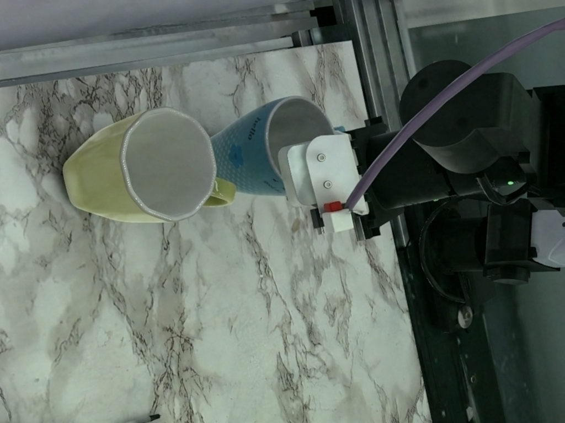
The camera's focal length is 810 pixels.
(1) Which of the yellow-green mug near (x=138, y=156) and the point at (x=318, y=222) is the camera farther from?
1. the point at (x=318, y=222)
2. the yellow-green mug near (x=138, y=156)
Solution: 2. the yellow-green mug near (x=138, y=156)
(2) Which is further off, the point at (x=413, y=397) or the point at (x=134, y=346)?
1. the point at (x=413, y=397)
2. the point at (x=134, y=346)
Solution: 1. the point at (x=413, y=397)
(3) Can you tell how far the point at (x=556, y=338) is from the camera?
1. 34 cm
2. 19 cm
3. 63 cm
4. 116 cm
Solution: 4. 116 cm
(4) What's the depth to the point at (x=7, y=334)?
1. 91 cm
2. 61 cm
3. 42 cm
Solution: 2. 61 cm
